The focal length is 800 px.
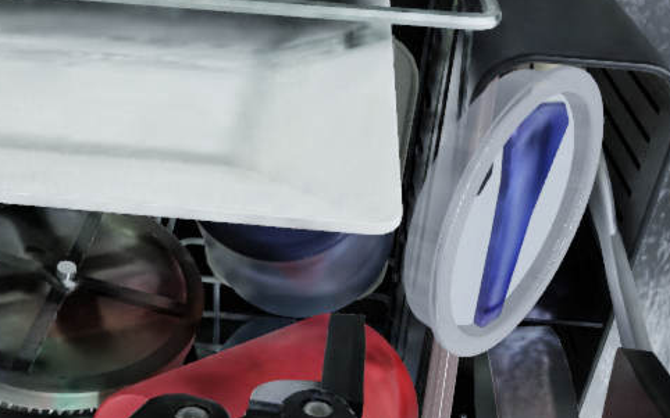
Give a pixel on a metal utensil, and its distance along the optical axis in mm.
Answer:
(605, 206), 267 mm

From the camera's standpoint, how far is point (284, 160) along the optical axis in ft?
0.582

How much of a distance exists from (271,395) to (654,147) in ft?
0.534

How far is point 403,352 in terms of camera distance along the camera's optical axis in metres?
0.323

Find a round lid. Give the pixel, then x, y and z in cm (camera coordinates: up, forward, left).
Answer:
(515, 199), at (0.3, 23.2, -5.2)

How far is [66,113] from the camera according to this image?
0.195 metres

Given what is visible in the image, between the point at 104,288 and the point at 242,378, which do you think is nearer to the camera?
the point at 242,378

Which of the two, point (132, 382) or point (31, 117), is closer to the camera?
point (31, 117)

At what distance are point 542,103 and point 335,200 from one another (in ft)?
0.296

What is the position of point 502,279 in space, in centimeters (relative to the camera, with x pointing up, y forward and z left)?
(-2.2, 24.8, -5.1)

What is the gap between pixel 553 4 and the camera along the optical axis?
25.9 cm

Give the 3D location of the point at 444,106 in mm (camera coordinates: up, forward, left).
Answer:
(33, 262, -35)

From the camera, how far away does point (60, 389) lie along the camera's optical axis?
0.224m

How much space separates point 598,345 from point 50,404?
18.0 cm

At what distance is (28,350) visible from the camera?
230 mm

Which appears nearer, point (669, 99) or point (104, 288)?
point (669, 99)

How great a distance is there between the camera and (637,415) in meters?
0.148

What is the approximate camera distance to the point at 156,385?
0.716 ft

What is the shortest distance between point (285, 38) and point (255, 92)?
3.2 cm
